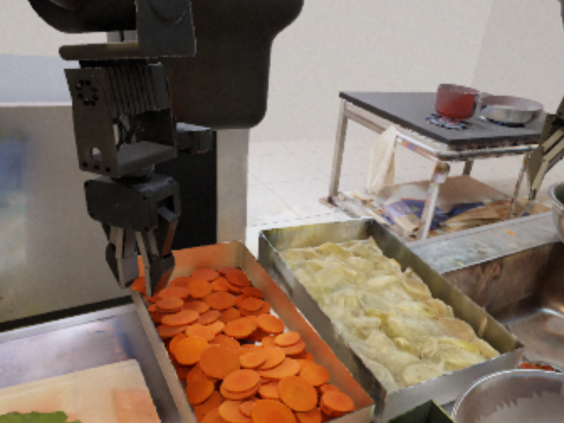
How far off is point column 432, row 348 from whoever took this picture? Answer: 56.1 centimetres
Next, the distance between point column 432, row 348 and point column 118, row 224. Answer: 39.3 centimetres
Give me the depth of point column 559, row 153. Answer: 52.0 centimetres
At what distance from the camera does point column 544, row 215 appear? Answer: 105.2 centimetres
